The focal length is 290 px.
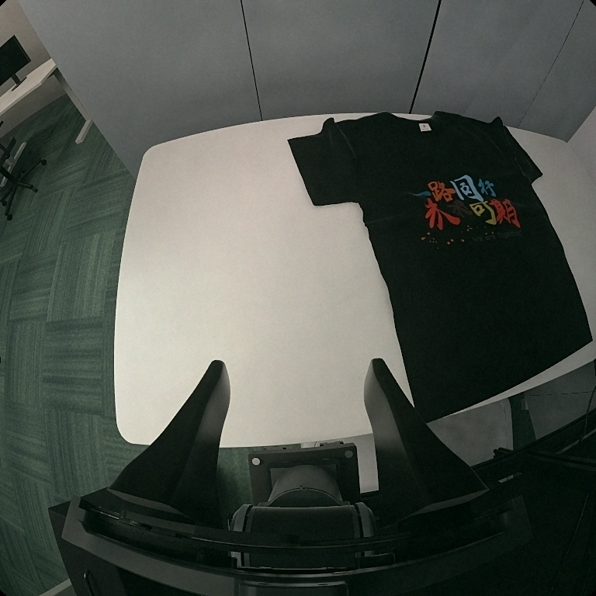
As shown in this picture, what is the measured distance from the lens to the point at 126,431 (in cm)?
35.5

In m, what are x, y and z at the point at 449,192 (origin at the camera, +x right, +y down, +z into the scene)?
(0.277, -0.193, 0.450)

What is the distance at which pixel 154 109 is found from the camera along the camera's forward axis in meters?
0.499

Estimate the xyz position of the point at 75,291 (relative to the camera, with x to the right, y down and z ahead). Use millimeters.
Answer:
(-1241, -37, 1270)

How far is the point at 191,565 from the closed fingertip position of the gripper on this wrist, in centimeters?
9.1

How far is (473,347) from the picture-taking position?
367 millimetres

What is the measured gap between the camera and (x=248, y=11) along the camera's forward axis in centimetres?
32.5

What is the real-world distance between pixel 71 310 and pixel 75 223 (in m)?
0.600

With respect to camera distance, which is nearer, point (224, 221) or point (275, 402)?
point (275, 402)

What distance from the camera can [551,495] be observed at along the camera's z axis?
0.864 ft

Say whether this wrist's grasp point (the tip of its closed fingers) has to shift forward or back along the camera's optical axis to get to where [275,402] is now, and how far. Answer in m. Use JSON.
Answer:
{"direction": "forward", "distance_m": 0.237}

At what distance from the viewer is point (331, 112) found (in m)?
0.590

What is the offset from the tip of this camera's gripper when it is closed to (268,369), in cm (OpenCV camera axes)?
(-3.9, 6.2, 25.1)

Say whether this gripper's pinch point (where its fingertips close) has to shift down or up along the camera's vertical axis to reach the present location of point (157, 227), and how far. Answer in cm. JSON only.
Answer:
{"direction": "up", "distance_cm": 15.8}

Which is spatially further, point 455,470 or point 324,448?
point 324,448

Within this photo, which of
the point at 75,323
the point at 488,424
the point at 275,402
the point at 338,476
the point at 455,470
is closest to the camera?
the point at 455,470

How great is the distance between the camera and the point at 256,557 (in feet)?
0.414

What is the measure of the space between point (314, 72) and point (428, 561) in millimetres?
695

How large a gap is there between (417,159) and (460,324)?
1.044 feet

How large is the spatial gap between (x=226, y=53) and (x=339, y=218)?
0.411 m

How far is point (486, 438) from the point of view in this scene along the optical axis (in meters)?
0.663

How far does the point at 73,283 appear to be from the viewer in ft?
4.218

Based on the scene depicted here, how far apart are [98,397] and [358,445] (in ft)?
3.927

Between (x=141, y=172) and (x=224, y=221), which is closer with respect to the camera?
(x=224, y=221)

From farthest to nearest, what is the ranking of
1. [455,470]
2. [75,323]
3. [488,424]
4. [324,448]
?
[75,323] > [488,424] > [324,448] > [455,470]

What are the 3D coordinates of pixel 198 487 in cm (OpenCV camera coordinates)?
(-3.5, 6.6, 8.1)

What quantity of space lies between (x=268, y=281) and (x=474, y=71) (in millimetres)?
692
